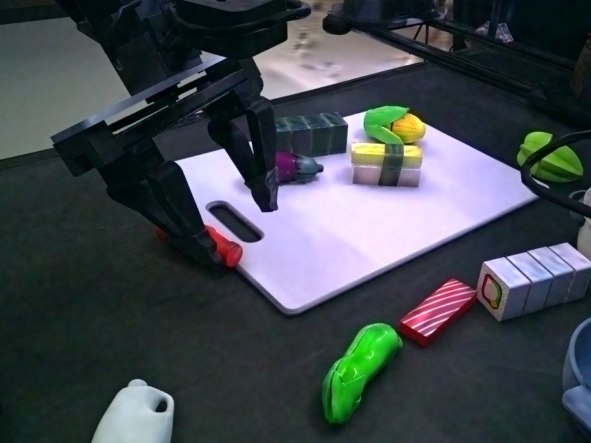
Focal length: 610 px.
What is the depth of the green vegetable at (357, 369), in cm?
41.3
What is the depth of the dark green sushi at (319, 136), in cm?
71.2
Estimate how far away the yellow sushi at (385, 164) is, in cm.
64.5
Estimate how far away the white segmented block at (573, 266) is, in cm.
52.4
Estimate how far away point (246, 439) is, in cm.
38.3
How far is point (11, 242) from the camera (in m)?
0.53
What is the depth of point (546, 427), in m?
0.41
